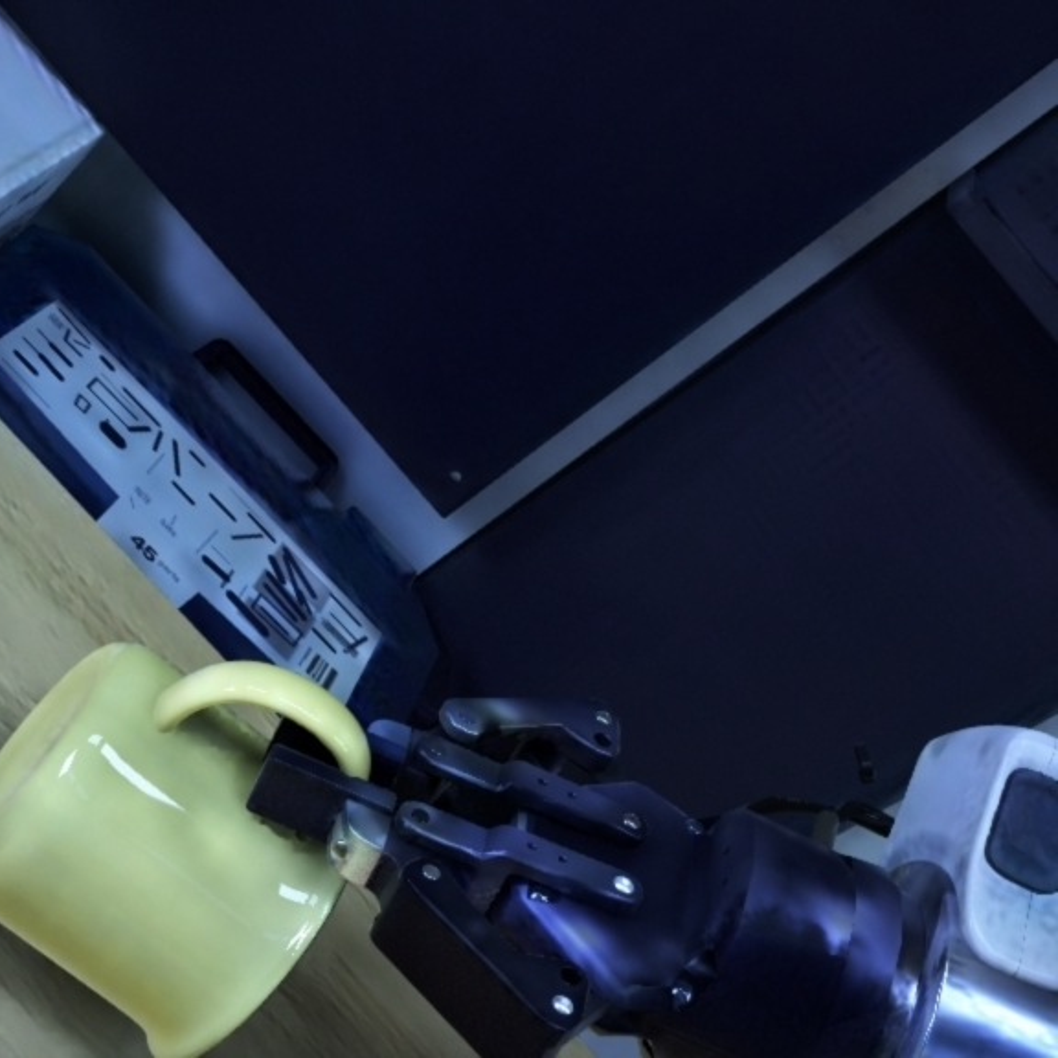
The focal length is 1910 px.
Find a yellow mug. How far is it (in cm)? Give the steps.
Location: (107, 805)
Edge pixels: (57, 964), (301, 676)
Apparent span = sqrt((301 - 57)^2 + (964 - 676)^2) = 377 px
Physical span ≈ 10.7 cm
Distance from the camera = focal length * physical span / apparent span = 1910 * 10.7 / 377 = 54.2 cm
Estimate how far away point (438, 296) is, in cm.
114.4
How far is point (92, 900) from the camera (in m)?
0.510
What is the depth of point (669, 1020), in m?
0.499
